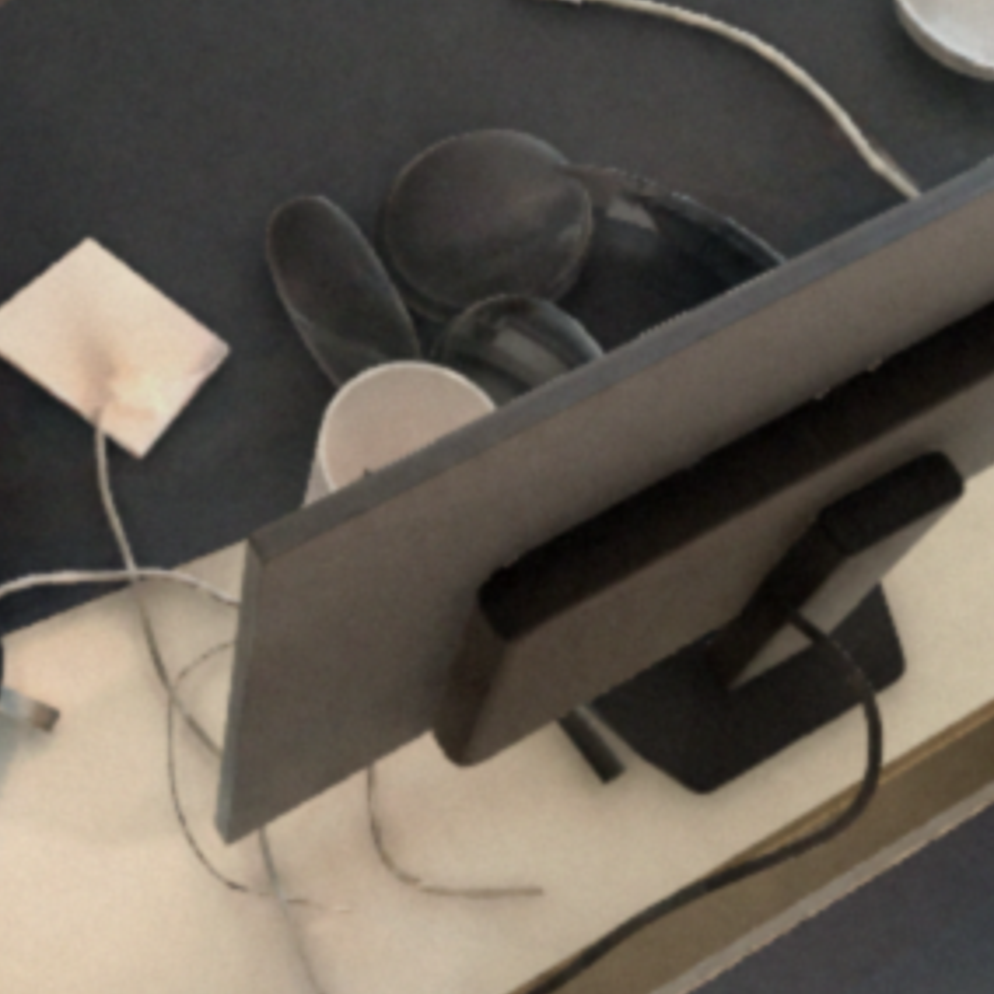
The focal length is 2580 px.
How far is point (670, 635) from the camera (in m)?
1.012
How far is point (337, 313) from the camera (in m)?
1.128
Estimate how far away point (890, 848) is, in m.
1.819
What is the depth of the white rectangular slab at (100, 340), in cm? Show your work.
True size: about 8.8 cm
Endpoints: (28, 284), (184, 405)
Size in pixels = sqrt((184 - 28)^2 + (405 - 284)^2) = 197 px
Depth = focal length * true size / size in pixels = 2580 * 8.8 / 197 = 115.2 cm
